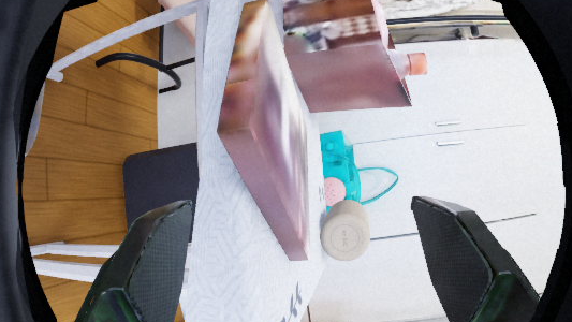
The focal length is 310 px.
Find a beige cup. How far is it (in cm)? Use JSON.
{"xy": [341, 235], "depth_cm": 43.8}
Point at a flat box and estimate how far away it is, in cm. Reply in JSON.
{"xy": [263, 158], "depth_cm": 15.3}
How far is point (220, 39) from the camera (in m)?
0.18
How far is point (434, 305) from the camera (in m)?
1.08
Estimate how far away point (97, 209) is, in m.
0.87
